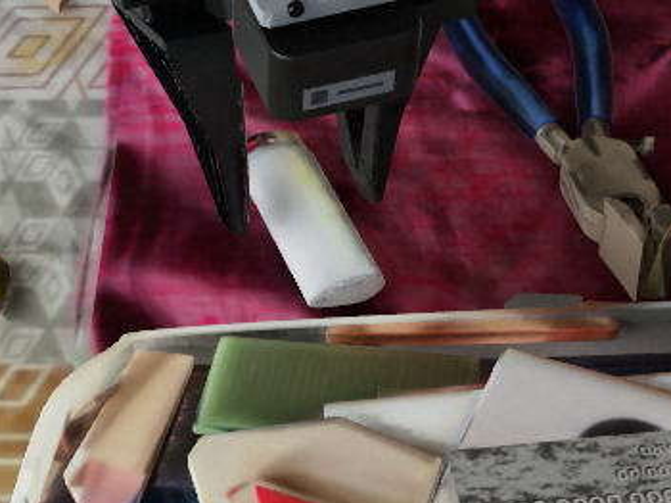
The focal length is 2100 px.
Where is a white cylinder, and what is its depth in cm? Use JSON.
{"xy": [311, 240], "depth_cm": 65.9}
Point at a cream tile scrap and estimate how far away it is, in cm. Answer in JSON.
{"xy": [405, 482], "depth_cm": 52.5}
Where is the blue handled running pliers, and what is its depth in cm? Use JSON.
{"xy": [614, 200], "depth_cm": 64.5}
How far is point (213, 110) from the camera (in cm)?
61.9
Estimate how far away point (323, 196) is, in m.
0.673
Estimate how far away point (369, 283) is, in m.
0.649
